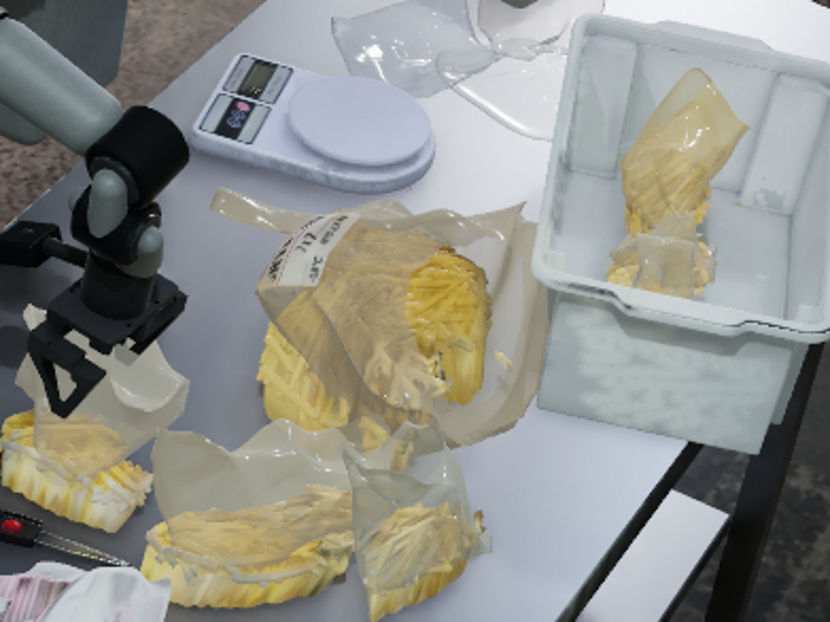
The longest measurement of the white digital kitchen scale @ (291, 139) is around 23 centimetres.
